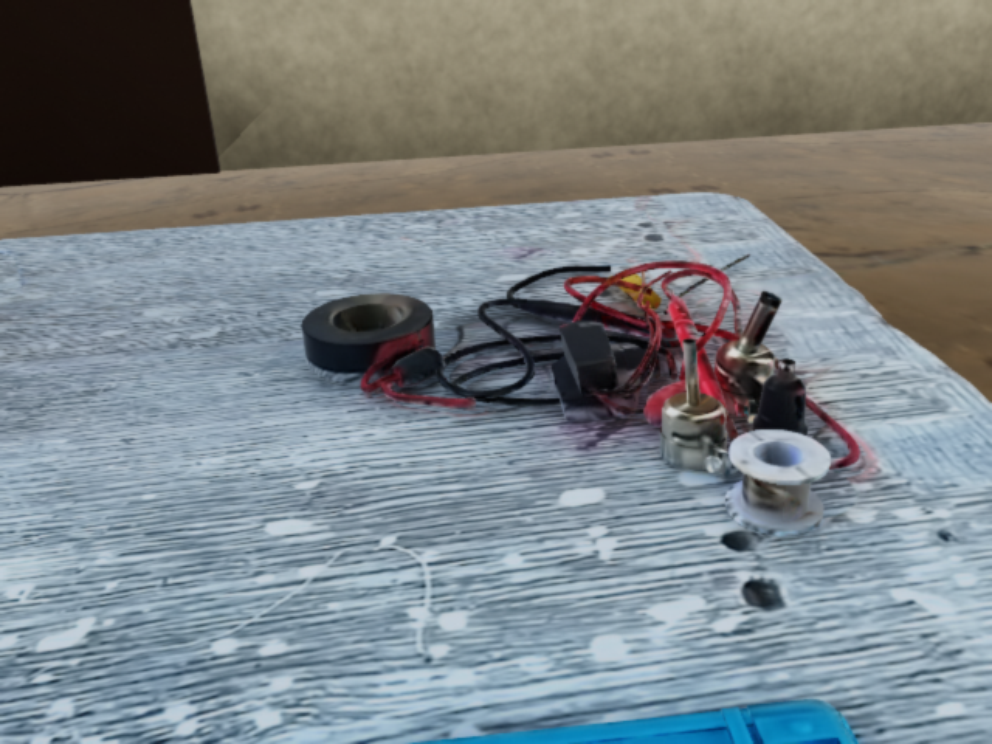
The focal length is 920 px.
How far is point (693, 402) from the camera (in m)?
0.335
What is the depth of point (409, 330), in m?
0.413
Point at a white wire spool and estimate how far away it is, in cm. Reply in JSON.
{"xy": [768, 461], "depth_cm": 31.5}
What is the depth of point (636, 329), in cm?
43.7
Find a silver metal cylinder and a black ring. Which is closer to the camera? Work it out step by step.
Silver metal cylinder: at (692, 439), depth: about 33.2 cm
Black ring: at (340, 346), depth: about 40.3 cm
Compare the depths: 33.2 < 40.3
Closer: silver metal cylinder
